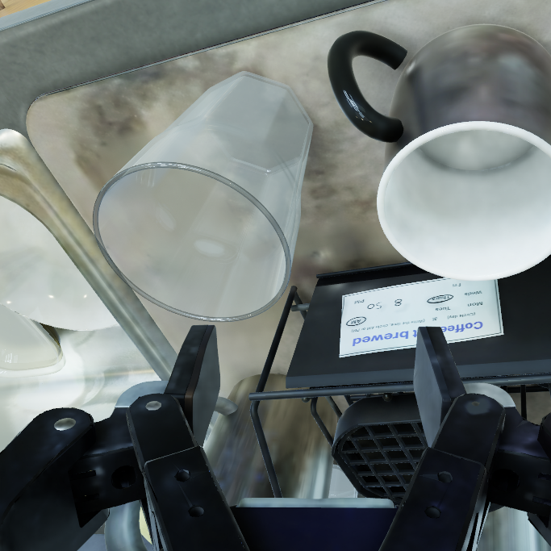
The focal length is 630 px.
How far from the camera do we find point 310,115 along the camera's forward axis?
1.178 feet

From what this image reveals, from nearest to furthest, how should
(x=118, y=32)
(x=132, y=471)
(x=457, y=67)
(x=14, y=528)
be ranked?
(x=14, y=528)
(x=132, y=471)
(x=457, y=67)
(x=118, y=32)

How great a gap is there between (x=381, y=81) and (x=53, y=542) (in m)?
0.277

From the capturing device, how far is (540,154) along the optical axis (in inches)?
12.59

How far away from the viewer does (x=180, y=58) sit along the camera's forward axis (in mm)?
356

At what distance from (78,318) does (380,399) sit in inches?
17.71

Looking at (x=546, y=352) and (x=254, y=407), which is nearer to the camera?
(x=546, y=352)

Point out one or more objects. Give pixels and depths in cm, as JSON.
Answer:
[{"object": "black mug", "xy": [478, 125], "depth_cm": 23.3}, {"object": "clear plastic container", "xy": [215, 249], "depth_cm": 34.8}]

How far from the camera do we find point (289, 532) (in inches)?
4.44

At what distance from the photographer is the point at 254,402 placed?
1.247 ft

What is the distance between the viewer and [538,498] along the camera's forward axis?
0.136 m

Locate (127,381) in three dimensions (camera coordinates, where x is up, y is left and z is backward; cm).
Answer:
(-13.5, 18.7, -81.7)

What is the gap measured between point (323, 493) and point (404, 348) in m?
0.179

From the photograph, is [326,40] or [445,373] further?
[326,40]

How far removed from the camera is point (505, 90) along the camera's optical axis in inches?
9.85

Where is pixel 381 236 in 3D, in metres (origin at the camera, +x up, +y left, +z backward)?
(0.025, -0.069, -0.405)

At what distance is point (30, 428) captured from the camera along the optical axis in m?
0.139

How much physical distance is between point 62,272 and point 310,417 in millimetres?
353
